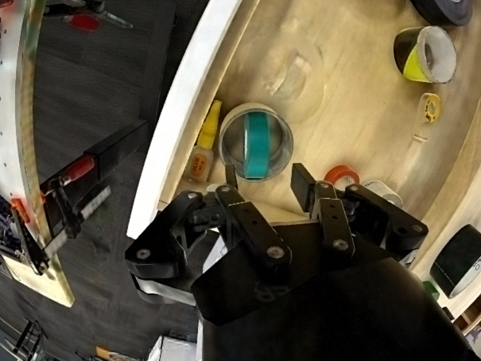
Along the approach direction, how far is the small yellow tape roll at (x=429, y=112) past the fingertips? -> 104mm in the pointing direction.
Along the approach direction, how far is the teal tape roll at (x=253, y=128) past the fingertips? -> 47mm in the pointing direction.
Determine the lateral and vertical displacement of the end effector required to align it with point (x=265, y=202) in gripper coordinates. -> Move 25mm to the right and 96mm down.
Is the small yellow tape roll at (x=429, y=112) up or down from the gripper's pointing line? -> It's up.
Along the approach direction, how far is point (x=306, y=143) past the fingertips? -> 110mm in the pointing direction.
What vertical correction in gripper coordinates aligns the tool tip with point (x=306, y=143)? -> Go 10mm down.
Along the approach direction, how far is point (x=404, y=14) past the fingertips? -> 110mm in the pointing direction.
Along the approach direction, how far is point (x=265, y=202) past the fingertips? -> 110mm in the pointing direction.
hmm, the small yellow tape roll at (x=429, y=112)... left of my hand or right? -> The answer is right.
